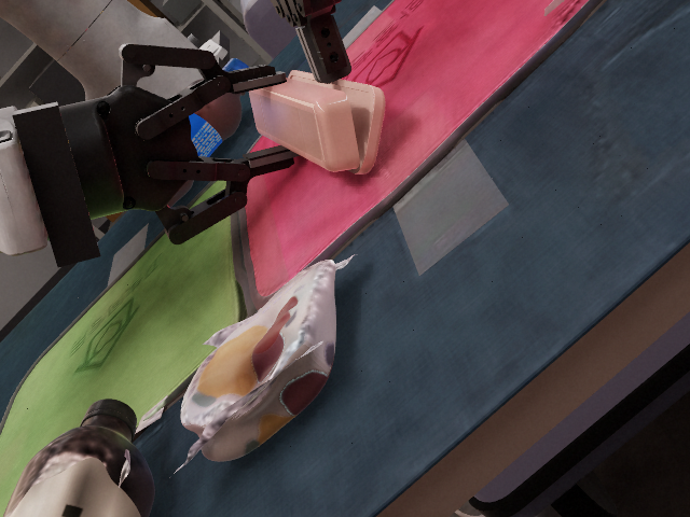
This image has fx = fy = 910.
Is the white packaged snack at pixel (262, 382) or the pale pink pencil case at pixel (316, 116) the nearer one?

the white packaged snack

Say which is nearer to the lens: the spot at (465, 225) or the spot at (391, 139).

the spot at (465, 225)

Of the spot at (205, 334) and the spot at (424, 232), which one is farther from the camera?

the spot at (205, 334)

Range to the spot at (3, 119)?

about 0.557 metres

